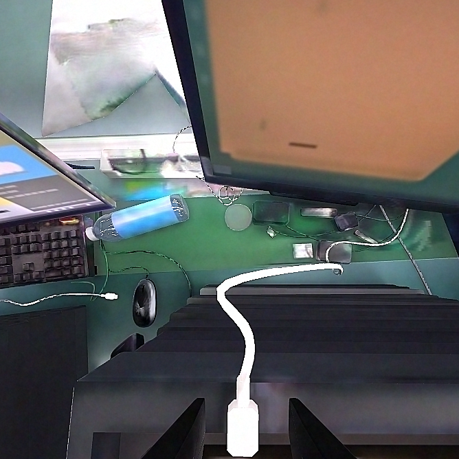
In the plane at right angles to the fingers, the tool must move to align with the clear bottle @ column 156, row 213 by 18.4 centimeters to the left and 11.2 centimeters up.
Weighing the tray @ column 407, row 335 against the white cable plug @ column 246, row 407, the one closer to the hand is the white cable plug.
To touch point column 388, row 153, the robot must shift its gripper 19.9 centimeters to the right, 17.9 centimeters up and 21.1 centimeters forward.
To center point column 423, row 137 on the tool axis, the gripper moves 22.3 centimeters to the right and 18.7 centimeters up.
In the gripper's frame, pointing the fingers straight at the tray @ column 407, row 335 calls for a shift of 13.7 centimeters to the right and 2.0 centimeters down.
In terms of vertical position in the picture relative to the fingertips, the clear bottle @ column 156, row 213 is further up.
